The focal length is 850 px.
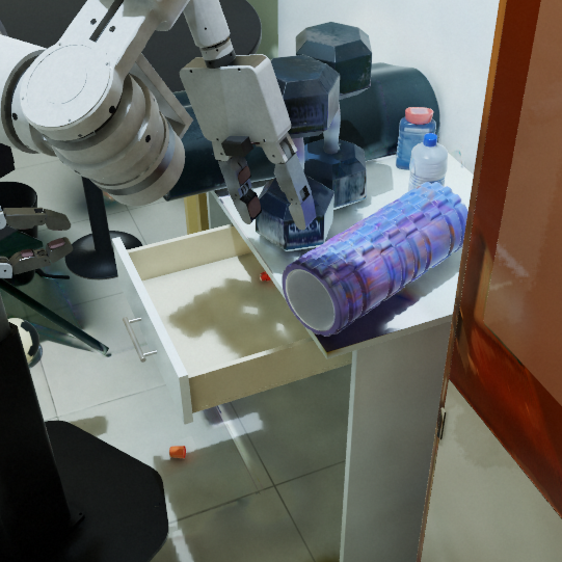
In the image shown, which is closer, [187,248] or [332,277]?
[332,277]

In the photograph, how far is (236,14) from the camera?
2.421 meters

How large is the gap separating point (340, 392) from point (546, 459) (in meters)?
1.368

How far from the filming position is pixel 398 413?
1.550m

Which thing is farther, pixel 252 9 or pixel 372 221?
pixel 252 9

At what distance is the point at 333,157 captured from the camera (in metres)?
1.631

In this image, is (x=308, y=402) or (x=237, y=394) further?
(x=308, y=402)

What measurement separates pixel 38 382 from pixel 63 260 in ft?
1.887

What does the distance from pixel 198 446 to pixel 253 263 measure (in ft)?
2.256

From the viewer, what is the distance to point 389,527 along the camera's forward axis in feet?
5.812

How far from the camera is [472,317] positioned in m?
1.096

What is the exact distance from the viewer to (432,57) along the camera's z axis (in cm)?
181.1

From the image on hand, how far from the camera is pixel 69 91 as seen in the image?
0.829 metres

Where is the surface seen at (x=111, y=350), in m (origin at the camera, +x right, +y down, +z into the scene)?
(-0.498, 0.205, 2.507)

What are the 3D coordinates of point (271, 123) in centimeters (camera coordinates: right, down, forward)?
(-1.4, -23.6, 129.0)

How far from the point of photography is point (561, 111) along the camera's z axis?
83.4 cm

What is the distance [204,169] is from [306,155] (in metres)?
0.201
